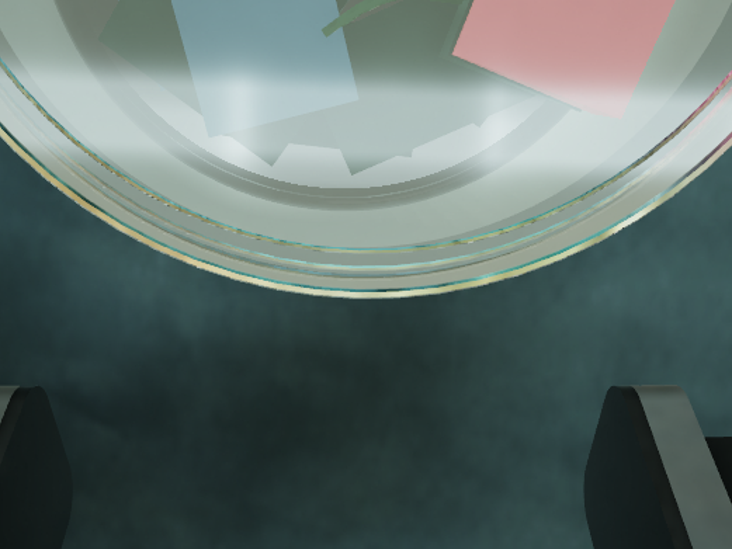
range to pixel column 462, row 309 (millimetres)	156
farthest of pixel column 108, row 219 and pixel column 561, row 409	pixel column 561, row 409
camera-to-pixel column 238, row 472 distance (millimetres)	162
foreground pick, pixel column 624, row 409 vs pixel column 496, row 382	pixel column 624, row 409
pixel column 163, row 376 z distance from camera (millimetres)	158
